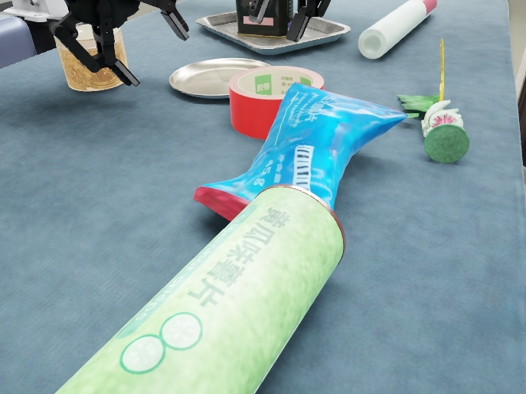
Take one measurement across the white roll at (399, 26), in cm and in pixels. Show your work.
Real span ≈ 4.3 cm
Edges: (389, 13), (406, 34)
Apparent span = √((406 − 389)² + (34 − 13)²) = 27 px
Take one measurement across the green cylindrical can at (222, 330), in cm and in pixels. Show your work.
Real span ≈ 6.1 cm
Edges: (171, 279), (266, 375)
Apparent span = √((266 − 171)² + (375 − 279)²) = 135 px
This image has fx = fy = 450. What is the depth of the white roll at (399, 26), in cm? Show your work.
Distance from the camera = focal length × real span / apparent span = 450 × 4.3 / 27 = 71.7 cm
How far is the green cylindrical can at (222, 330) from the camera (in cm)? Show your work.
Distance from the camera = focal length × real span / apparent span = 450 × 6.1 / 135 = 20.3 cm
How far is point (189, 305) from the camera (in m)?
0.19
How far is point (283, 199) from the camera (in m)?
0.26
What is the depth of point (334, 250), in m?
0.25
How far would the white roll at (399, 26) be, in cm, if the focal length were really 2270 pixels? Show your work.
Distance from the camera = focal length × real span / apparent span = 2270 × 4.3 / 27 = 361.5 cm
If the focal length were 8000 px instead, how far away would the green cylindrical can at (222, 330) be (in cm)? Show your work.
Distance from the camera = focal length × real span / apparent span = 8000 × 6.1 / 135 = 361.5 cm
